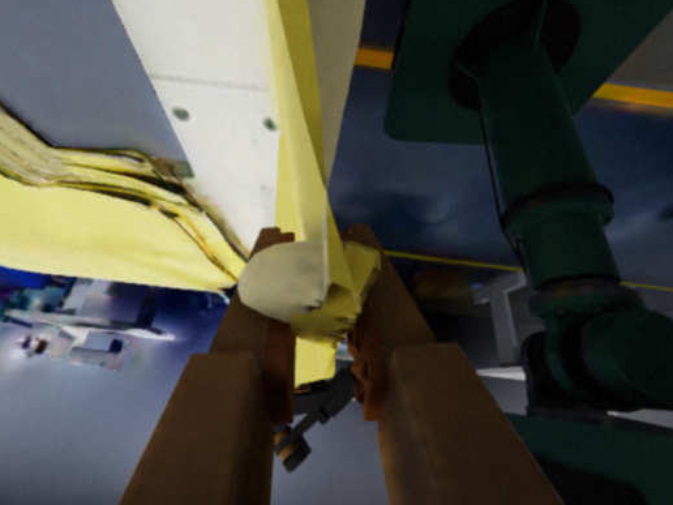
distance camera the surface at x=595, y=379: Maybe 364 millimetres.
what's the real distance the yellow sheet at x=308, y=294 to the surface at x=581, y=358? I'd say 476 millimetres.
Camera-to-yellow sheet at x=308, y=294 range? Roughly 29 millimetres from the viewpoint.
